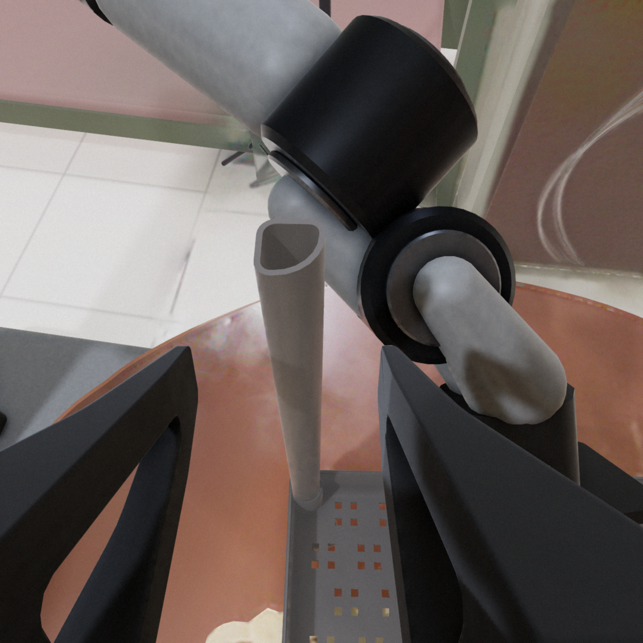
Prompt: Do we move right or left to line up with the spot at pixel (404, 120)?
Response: right

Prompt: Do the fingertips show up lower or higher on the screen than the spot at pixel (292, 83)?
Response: lower

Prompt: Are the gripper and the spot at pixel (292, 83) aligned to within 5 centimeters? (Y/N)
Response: Y

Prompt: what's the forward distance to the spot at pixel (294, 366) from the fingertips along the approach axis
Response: 1.8 centimeters

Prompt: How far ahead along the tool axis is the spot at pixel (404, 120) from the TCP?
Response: 9.6 centimeters

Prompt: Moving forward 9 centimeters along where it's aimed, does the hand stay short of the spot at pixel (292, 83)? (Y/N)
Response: Y

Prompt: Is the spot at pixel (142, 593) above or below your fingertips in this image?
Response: below

